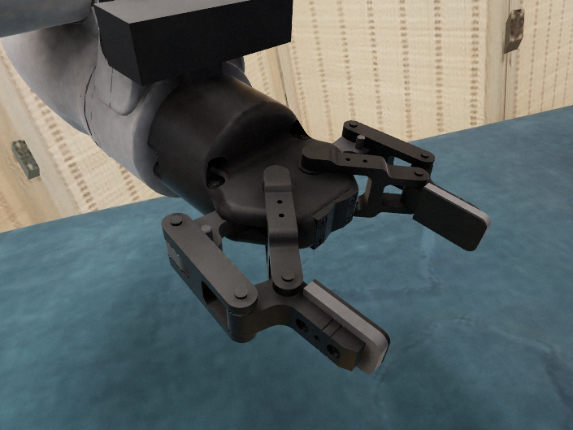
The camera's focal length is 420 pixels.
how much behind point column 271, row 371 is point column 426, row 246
9 cm.
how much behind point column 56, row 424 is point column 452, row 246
8 cm.
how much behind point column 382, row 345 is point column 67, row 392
20 cm.
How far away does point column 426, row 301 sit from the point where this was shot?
33 cm.
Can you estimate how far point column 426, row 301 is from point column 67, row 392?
29 cm.
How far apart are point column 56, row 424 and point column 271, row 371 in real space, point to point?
16 cm.
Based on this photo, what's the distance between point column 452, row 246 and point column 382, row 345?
28 cm.
